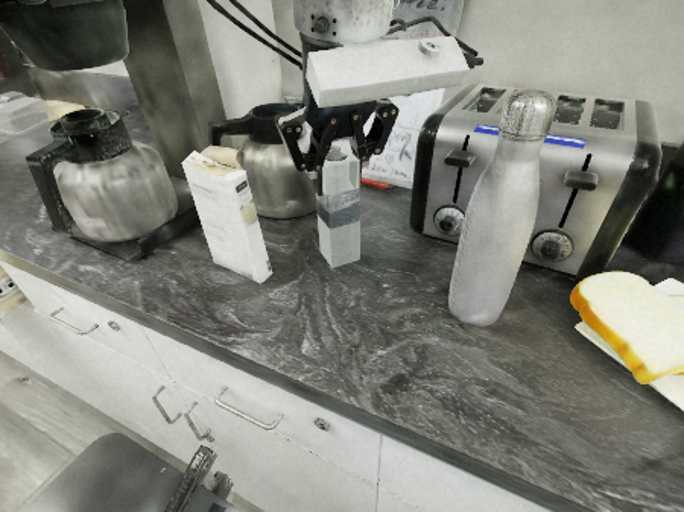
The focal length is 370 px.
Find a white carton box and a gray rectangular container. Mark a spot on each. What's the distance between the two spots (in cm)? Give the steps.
White carton box: pixel (225, 201), depth ≈ 46.4 cm
Gray rectangular container: pixel (342, 237), depth ≈ 50.6 cm
Difference in the image plane ≈ 15.1 cm
Depth difference = 50.6 − 46.4 = 4.2 cm
Distance = √(difference in the image plane² + depth difference²) = √(15.1² + 4.2²) = 15.7 cm
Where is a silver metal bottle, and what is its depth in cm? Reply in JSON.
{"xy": [485, 252], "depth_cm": 39.0}
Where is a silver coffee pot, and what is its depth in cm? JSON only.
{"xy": [91, 176], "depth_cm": 54.9}
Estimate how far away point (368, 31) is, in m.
0.315
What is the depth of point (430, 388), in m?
0.405
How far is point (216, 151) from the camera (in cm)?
48.2
